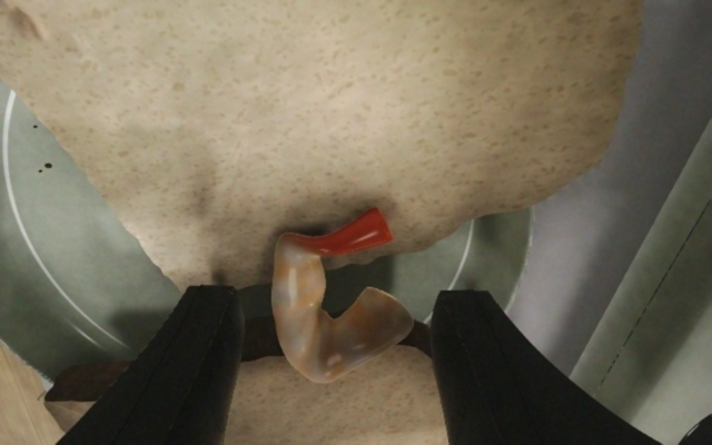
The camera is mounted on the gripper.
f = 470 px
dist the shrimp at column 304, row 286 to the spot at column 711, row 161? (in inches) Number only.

4.2

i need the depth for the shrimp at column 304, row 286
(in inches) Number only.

5.1

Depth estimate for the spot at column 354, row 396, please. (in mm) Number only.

148

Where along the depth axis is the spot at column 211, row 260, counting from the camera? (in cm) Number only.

14.2

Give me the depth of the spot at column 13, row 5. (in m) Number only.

0.096

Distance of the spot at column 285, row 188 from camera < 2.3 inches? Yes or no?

no

